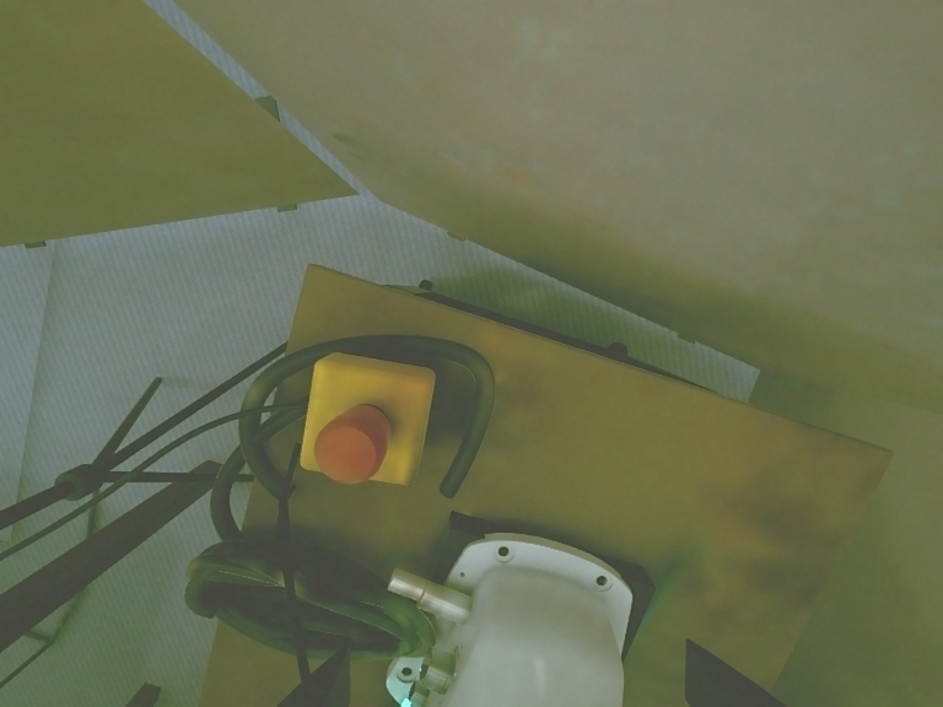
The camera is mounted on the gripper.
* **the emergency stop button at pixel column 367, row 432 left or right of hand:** left
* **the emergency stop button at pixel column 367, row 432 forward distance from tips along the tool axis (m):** 0.109
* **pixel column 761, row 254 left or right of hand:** right
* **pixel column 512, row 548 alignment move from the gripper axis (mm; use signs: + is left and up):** -22, -75
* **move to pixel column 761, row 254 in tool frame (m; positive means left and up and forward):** -0.180, 0.139, 0.164
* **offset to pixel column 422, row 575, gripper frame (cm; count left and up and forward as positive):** 5.1, -11.5, 23.9
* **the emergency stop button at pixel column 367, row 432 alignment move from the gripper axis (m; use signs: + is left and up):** 0.063, 0.034
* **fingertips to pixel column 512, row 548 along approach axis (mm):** 205
